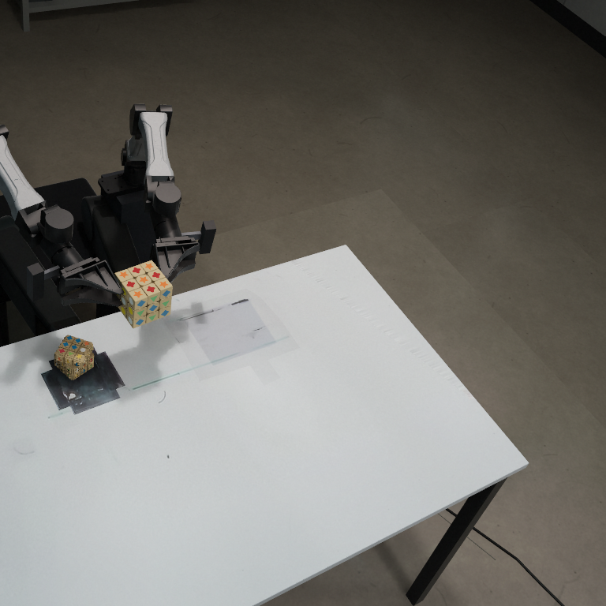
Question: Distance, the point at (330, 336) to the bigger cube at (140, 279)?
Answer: Approx. 1.7 feet

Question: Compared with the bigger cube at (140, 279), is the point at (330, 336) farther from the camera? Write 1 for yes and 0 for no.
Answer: 1

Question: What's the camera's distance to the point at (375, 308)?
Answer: Approx. 7.2 feet

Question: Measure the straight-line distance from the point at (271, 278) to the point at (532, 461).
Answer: Approx. 4.2 feet

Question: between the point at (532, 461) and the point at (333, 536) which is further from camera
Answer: The point at (532, 461)

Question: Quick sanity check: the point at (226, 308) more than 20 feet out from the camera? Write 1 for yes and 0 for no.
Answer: 0

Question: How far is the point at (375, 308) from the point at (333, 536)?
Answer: Approx. 2.2 feet

